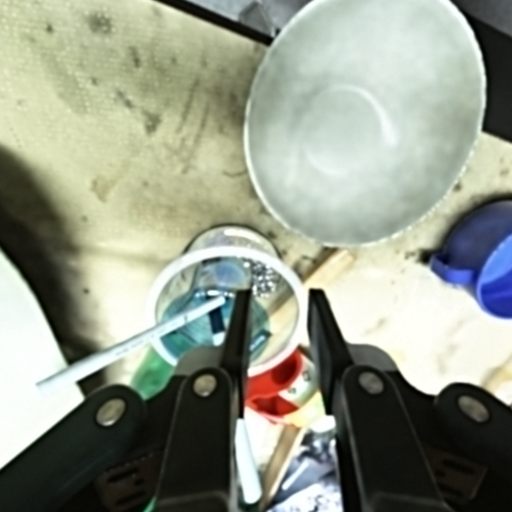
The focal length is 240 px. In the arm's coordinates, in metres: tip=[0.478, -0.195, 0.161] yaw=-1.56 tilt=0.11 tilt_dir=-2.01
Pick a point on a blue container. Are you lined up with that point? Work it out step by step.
Blue container: at (511, 263)
Spot straight below the gripper: (260, 217)
Error right in the image ≈ 0.261 m
Error up in the image ≈ -0.058 m
Image right, in the arm's axes = (cos(yaw), sin(yaw)) = (cos(-1.56), sin(-1.56)) = (0.011, -1.000)
Image up, in the arm's axes = (-sin(yaw), cos(yaw)) = (1.000, 0.011)
Move = error right · image right + error up · image up = 0.261 · (0.011, -1.000) + (-0.058) · (1.000, 0.011) = (-0.055, -0.262) m
Goal = tip + move = (0.478, -0.195) + (-0.055, -0.262) = (0.423, -0.457) m
Length of the move = √((-0.055)² + (-0.262)²) = 0.268 m
Lined up (within 0.02 m)? 0.268 ≥ 0.02, so no
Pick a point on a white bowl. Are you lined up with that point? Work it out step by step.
White bowl: at (371, 101)
Spot straight below the gripper: (260, 217)
Error right in the image ≈ 0.081 m
Error up in the image ≈ 0.088 m
Image right, in the arm's axes = (cos(yaw), sin(yaw)) = (cos(-1.56), sin(-1.56)) = (0.011, -1.000)
Image up, in the arm's axes = (-sin(yaw), cos(yaw)) = (1.000, 0.011)
Move = error right · image right + error up · image up = 0.081 · (0.011, -1.000) + 0.088 · (1.000, 0.011) = (0.089, -0.080) m
Goal = tip + move = (0.478, -0.195) + (0.089, -0.080) = (0.567, -0.275) m
Length of the move = √(0.089² + (-0.080)²) = 0.120 m
Lined up (within 0.02 m)? 0.120 ≥ 0.02, so no
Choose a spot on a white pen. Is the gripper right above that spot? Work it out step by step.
White pen: at (144, 337)
Spot straight below the gripper: (260, 217)
Error right in the image ≈ -0.070 m
Error up in the image ≈ -0.036 m
Image right, in the arm's axes = (cos(yaw), sin(yaw)) = (cos(-1.56), sin(-1.56)) = (0.011, -1.000)
Image up, in the arm's axes = (-sin(yaw), cos(yaw)) = (1.000, 0.011)
Move = error right · image right + error up · image up = -0.070 · (0.011, -1.000) + (-0.036) · (1.000, 0.011) = (-0.037, 0.070) m
Goal = tip + move = (0.478, -0.195) + (-0.037, 0.070) = (0.441, -0.125) m
Length of the move = √((-0.037)² + 0.070²) = 0.079 m
Lined up (within 0.02 m)? 0.079 ≥ 0.02, so no
